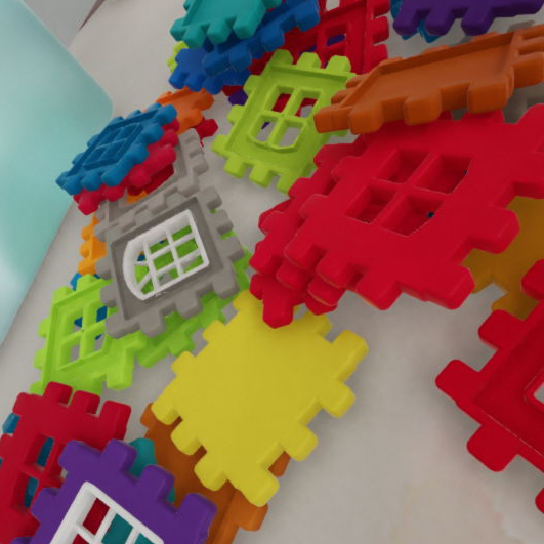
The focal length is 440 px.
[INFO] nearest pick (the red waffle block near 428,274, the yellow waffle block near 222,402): red waffle block
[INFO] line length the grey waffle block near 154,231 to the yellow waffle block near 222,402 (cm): 7.7
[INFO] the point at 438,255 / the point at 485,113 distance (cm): 4.0
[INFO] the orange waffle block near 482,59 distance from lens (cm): 12.9
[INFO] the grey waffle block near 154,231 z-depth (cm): 16.8
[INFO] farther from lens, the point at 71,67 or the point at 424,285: point at 71,67
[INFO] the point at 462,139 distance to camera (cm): 10.4
